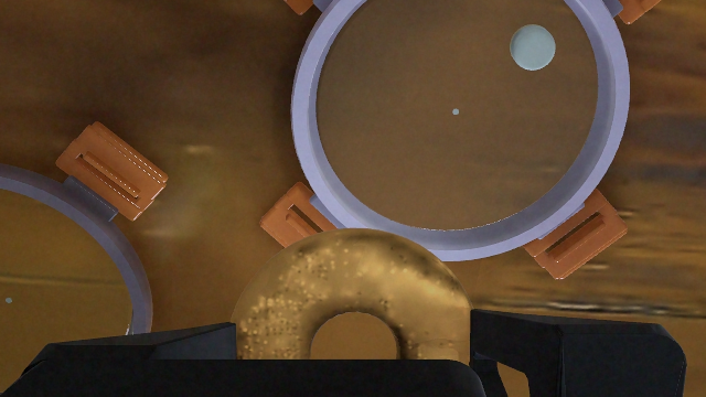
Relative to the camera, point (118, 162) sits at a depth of 28.0 centimeters.
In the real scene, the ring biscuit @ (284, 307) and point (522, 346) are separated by 6.4 centimeters, point to point.
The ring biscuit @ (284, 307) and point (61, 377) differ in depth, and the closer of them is point (61, 377).
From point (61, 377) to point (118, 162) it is 17.7 centimeters.
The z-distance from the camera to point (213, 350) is 16.0 centimeters.
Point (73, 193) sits 28.3 centimeters from the camera.
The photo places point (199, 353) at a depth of 14.9 centimeters.
